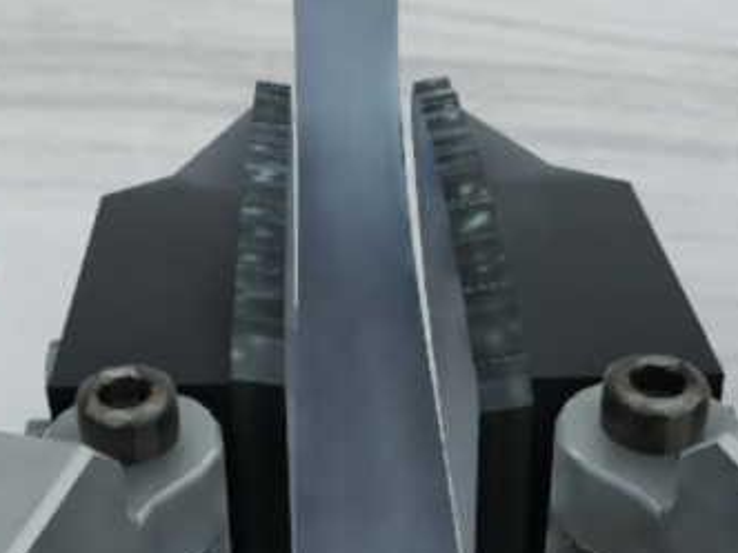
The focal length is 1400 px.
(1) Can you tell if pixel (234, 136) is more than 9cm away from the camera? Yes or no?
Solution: yes
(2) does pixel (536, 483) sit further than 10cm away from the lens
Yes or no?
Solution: no
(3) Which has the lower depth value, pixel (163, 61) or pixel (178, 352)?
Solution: pixel (178, 352)
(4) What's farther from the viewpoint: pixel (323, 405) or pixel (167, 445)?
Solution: pixel (323, 405)
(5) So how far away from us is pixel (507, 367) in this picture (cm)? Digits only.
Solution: 8.4
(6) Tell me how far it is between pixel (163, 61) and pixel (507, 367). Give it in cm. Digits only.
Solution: 21.8
